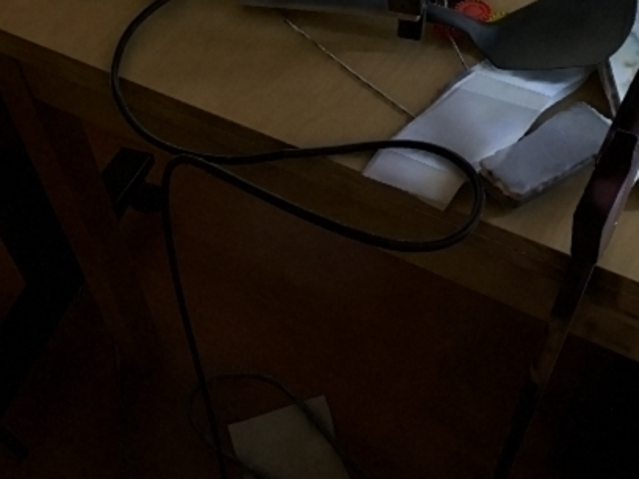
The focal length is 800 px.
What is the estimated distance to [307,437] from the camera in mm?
1291

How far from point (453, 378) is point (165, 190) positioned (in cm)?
80.8

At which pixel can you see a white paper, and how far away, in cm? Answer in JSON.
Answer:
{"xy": [478, 115], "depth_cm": 64.3}

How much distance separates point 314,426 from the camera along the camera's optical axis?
1302 mm

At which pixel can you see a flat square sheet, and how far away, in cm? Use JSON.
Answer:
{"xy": [279, 434], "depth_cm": 129.4}

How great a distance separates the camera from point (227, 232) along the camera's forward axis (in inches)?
61.26

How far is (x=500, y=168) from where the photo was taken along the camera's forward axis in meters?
0.596

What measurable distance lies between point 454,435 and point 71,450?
620 mm

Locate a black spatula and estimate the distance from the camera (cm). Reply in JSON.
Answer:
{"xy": [555, 24], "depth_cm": 68.8}

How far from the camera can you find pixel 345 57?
2.344ft

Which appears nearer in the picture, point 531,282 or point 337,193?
point 531,282

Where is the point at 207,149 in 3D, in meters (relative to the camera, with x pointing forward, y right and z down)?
(0.749, -0.106, -0.084)

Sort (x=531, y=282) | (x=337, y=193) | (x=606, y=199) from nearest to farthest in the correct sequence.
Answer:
1. (x=606, y=199)
2. (x=531, y=282)
3. (x=337, y=193)

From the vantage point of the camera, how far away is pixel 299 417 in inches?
51.63

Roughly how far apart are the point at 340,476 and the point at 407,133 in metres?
0.757

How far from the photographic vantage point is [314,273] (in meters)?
1.491

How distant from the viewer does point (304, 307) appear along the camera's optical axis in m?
1.445

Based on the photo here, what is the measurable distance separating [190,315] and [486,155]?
0.927 metres

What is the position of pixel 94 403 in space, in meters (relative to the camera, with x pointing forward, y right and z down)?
(1.337, -0.384, 0.280)
